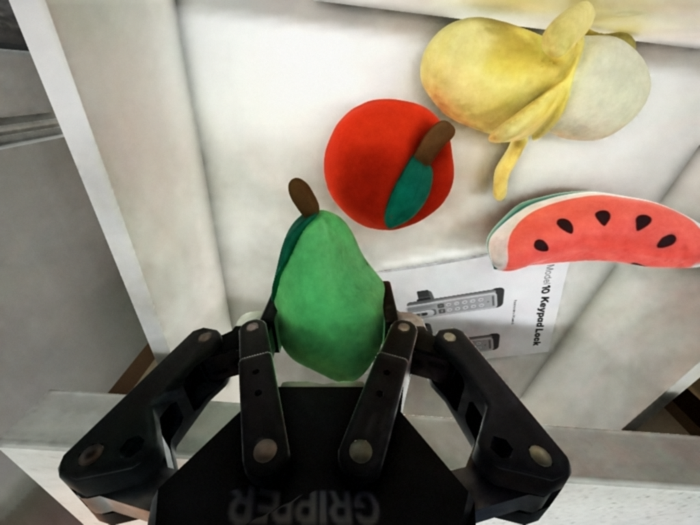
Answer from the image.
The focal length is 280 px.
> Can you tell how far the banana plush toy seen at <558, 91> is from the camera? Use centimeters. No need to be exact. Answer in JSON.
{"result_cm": 14}
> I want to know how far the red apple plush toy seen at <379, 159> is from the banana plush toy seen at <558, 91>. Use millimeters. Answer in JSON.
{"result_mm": 94}
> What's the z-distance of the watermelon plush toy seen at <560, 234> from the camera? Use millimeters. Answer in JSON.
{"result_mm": 194}
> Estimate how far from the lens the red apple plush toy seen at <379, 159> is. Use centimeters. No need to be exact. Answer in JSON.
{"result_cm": 14}
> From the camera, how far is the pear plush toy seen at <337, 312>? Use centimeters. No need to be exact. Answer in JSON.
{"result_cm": 12}
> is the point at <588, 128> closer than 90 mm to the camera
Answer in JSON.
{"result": false}
